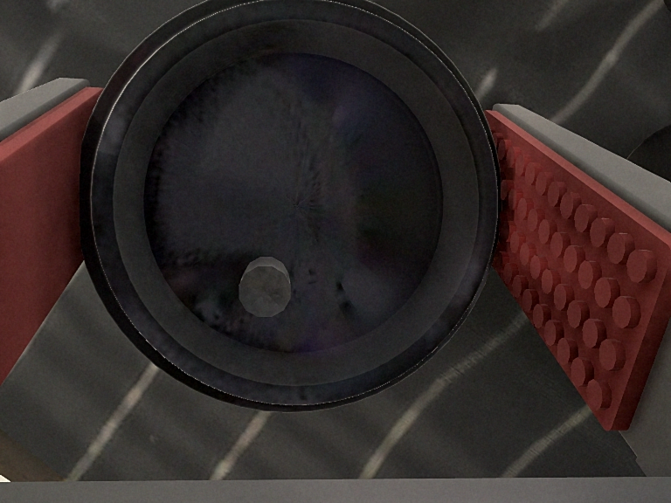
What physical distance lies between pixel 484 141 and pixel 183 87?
39 millimetres

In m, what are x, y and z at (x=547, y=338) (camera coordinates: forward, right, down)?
(0.074, 0.026, 0.011)

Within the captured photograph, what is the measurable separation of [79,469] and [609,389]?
19.5 cm

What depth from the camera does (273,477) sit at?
21.2cm

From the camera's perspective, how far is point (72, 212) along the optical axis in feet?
0.267

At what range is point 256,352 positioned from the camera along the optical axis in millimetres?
84

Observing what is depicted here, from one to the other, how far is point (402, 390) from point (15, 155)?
172 millimetres

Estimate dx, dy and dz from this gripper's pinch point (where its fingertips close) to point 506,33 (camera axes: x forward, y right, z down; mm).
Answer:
(96, 66, -57)

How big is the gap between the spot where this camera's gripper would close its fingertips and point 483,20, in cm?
12.6

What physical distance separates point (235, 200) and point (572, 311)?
0.152 feet

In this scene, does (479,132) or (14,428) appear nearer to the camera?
(479,132)

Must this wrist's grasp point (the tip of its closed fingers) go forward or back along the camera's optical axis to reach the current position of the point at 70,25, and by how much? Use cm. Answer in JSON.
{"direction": "forward", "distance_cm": 8.5}

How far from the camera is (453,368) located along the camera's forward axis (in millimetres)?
215

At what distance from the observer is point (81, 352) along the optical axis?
0.201 m

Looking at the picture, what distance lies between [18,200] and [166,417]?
0.158 m

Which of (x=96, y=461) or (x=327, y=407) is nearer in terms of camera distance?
(x=327, y=407)

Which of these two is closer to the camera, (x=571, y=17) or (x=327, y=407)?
(x=327, y=407)

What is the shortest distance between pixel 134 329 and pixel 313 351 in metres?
0.026

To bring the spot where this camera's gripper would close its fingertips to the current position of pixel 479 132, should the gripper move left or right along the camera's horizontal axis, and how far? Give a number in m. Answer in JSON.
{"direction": "right", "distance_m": 0.024}

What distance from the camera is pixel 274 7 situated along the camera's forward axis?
0.068 m

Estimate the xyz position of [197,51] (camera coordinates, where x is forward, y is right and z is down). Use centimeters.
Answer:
(6.9, -1.6, -2.3)

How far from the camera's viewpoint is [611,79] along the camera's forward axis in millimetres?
210

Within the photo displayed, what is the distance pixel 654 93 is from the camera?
0.698 ft

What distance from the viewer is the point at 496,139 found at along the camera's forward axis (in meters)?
0.093

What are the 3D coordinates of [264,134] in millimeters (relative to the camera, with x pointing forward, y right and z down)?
(84, -10, -16)
